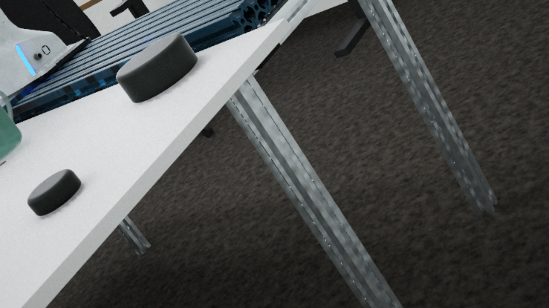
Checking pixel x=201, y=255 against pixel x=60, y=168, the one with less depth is pixel x=60, y=168.
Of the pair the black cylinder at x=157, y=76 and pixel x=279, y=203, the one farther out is pixel x=279, y=203.
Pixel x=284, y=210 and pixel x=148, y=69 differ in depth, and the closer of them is pixel x=148, y=69.
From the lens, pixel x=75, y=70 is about 1.52 m away.
